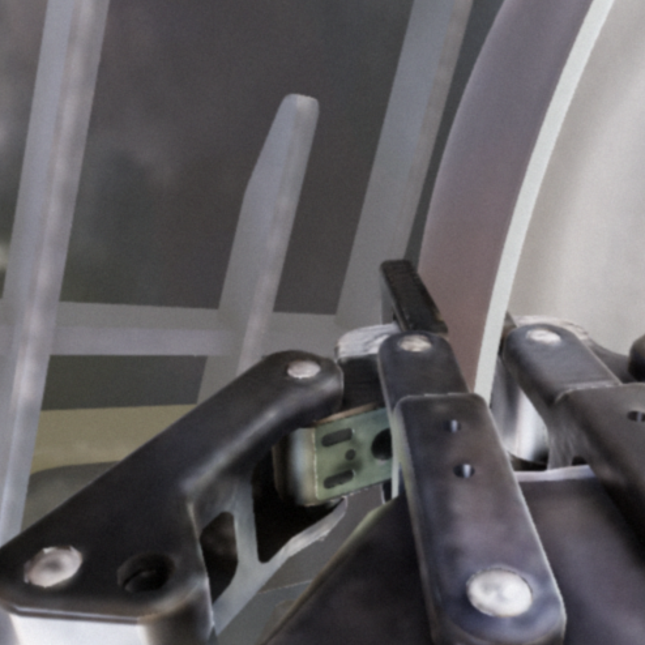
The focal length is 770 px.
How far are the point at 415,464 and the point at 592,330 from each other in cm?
15.2

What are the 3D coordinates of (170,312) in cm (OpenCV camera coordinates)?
(-4.0, -0.3, 20.4)

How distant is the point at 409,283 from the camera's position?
14.9 cm

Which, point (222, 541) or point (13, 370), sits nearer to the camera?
point (222, 541)

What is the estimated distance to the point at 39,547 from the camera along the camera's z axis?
0.083 meters

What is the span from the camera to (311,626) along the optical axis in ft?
0.250

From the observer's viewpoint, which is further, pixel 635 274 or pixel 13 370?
pixel 635 274

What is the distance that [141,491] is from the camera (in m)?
0.091

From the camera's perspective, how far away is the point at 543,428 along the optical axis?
12.4 centimetres

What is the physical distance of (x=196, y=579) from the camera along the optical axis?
0.079 metres

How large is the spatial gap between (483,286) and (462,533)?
59mm

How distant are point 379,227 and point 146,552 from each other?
0.154 m

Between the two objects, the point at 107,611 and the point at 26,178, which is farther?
the point at 26,178

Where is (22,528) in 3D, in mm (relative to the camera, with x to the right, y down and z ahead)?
(-81, 56, 210)

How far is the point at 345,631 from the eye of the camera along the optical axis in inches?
2.96

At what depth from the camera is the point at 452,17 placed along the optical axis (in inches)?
8.09

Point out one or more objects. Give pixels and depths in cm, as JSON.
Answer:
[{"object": "grate", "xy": [400, 158], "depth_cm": 21.8}]

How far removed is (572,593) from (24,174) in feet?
0.451
